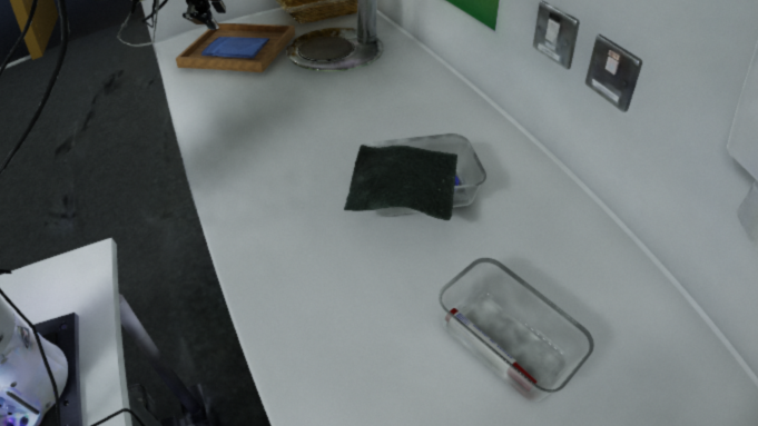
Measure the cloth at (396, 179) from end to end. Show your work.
Physical size ≈ 14.2 cm
Edges: (352, 175), (454, 185)
Size in the image = sqrt((454 - 352)^2 + (185 - 175)^2) = 102 px
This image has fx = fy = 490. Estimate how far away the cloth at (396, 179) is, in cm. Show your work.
Depth = focal length * physical size / size in the image = 490 * 14.2 / 102 = 68.2 cm
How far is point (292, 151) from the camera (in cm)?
80.6
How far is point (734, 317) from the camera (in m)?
0.516
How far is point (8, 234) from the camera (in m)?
1.932
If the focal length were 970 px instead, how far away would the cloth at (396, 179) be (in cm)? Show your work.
Depth = focal length * physical size / size in the image = 970 * 14.2 / 102 = 135.0 cm
